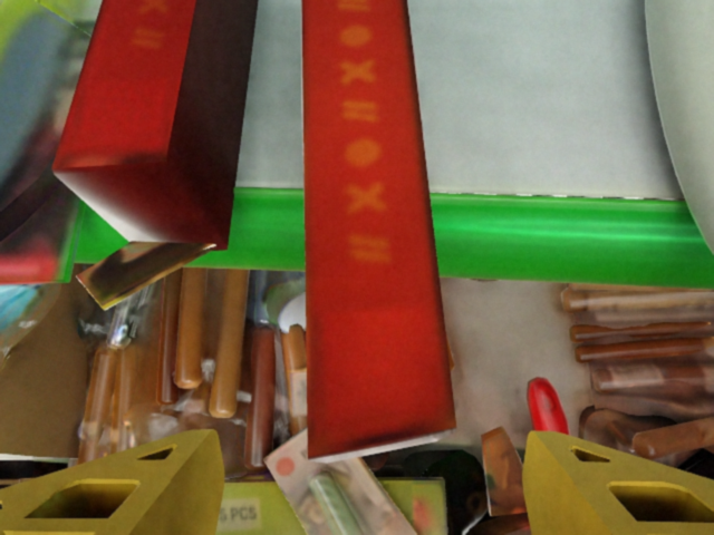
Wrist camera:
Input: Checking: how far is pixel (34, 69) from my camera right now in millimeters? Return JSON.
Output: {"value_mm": 177}
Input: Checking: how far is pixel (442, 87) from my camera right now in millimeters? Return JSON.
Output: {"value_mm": 186}
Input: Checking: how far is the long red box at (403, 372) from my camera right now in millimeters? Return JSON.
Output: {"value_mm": 99}
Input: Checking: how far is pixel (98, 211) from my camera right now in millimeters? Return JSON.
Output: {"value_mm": 136}
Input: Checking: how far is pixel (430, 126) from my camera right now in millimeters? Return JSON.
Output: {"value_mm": 180}
